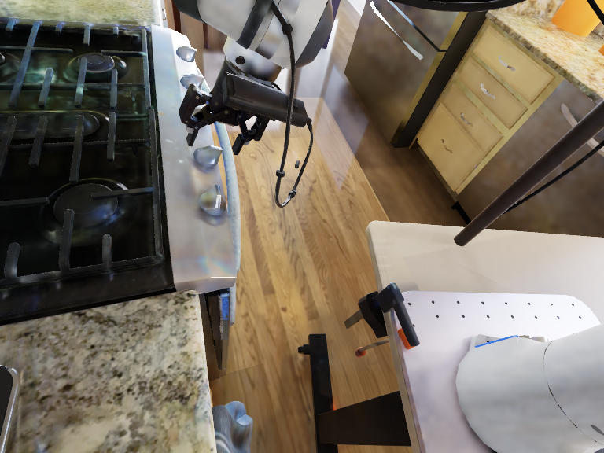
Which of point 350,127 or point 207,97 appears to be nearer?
point 207,97

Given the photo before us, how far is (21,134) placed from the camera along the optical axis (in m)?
0.548

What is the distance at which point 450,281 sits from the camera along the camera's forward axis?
0.591 metres

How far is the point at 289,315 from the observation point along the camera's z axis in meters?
1.373

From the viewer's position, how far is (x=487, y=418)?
0.407 metres

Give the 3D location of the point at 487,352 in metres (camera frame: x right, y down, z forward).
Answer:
(0.272, 0.184, 0.446)

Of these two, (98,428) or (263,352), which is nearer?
(98,428)

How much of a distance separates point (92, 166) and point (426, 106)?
6.446 feet

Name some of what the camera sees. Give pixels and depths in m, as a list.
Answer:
- stove grate [35,149]: 0.499 m
- stove knob [209,156]: 0.577 m

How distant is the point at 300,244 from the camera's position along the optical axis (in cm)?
160.1

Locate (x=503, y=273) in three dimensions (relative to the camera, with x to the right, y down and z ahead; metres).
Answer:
(0.415, 0.096, 0.628)

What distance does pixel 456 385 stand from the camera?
454mm

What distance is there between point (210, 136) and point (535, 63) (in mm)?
1529

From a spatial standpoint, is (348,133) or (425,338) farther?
(348,133)

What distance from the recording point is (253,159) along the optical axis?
1894 millimetres

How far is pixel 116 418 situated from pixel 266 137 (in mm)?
1876

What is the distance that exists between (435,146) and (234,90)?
1.886m

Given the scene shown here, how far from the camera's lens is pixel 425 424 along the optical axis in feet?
1.386
